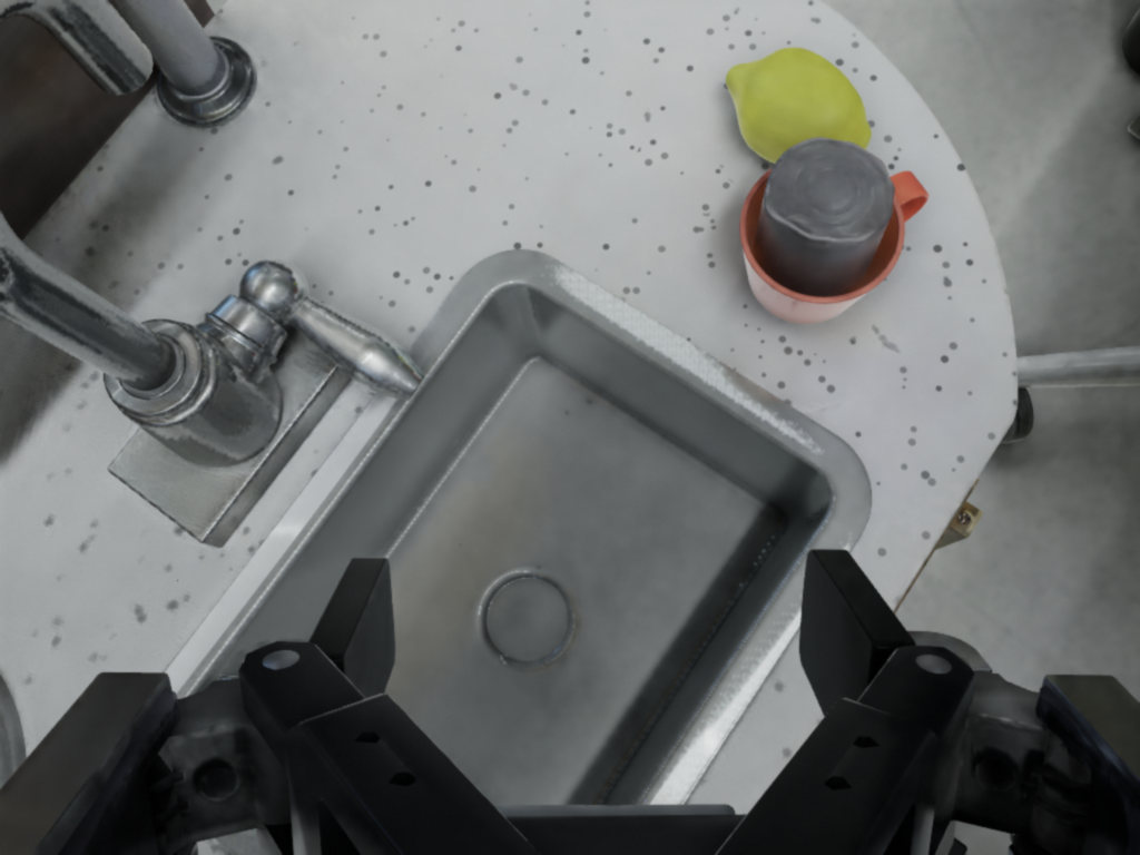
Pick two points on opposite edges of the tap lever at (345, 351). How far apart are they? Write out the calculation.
True span ≈ 7.3 cm
Edge pixels: (240, 281), (411, 395)
Span in the image = √((411 − 240)² + (395 − 281)²) = 206 px
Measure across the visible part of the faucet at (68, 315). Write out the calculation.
True span ≈ 1.8 cm
Edge pixels: (47, 342), (89, 289)
Span in the image = √((89 − 47)² + (342 − 289)²) = 68 px
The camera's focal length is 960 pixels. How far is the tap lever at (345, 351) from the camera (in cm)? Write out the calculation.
Depth = focal length × true span ÷ span in the image = 960 × 7.3 ÷ 206 = 34.0 cm
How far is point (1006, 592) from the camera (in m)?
0.88
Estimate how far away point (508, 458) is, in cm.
44.6
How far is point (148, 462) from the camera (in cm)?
37.0
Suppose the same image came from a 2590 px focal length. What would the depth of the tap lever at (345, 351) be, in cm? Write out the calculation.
Depth = focal length × true span ÷ span in the image = 2590 × 7.3 ÷ 206 = 91.8 cm
